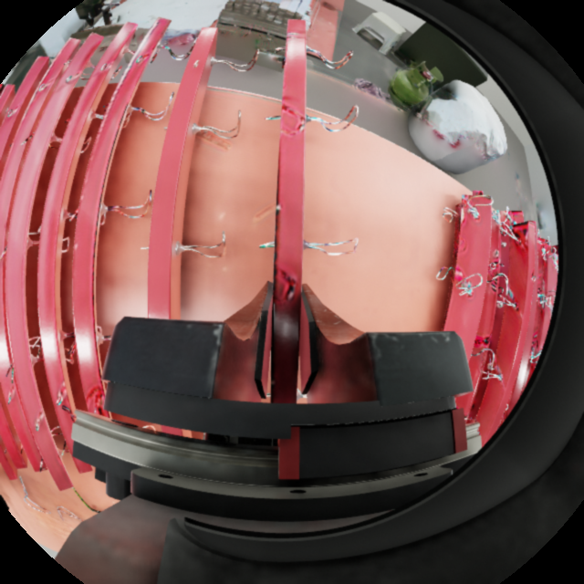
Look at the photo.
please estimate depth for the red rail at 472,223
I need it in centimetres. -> 20.7
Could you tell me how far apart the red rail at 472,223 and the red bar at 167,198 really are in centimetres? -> 27.9
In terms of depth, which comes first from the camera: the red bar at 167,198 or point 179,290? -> red bar at 167,198
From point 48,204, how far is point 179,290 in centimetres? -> 11.9
